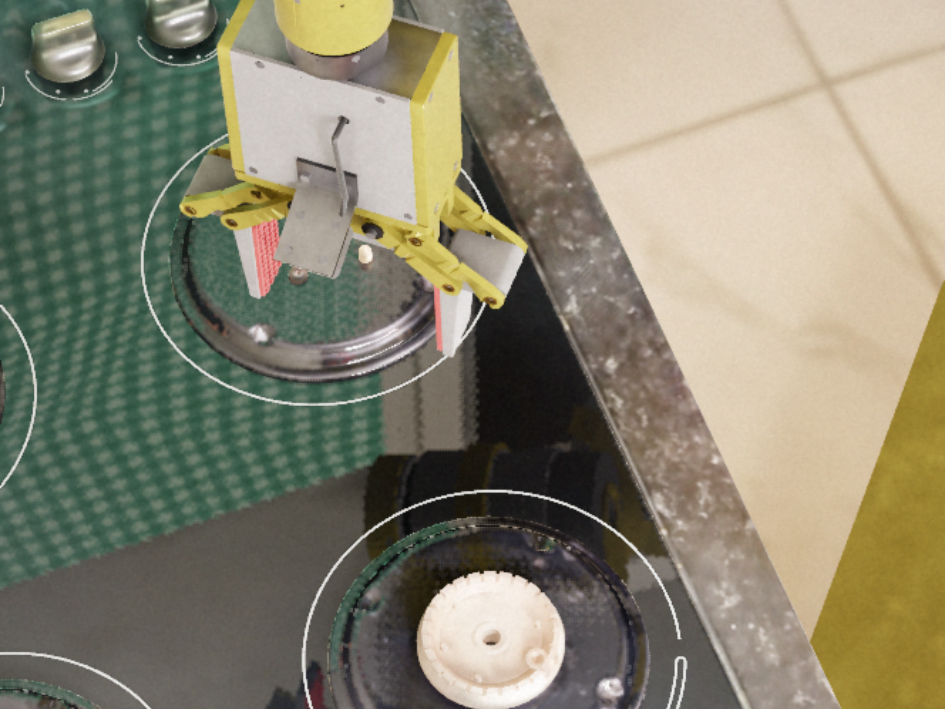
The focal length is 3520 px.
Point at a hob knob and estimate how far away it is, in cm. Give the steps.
Pixel: (67, 51)
Edges: (31, 59), (101, 38)
Size in the image = sqrt((101 - 31)**2 + (59 - 38)**2) = 73 px
Actual size ~ 4.0 cm
Distance = focal length * actual size / size in the image = 3520 * 4.0 / 73 = 192.9 cm
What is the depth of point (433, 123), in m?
1.45
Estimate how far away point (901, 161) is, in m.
3.00
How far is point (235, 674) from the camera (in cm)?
174.5
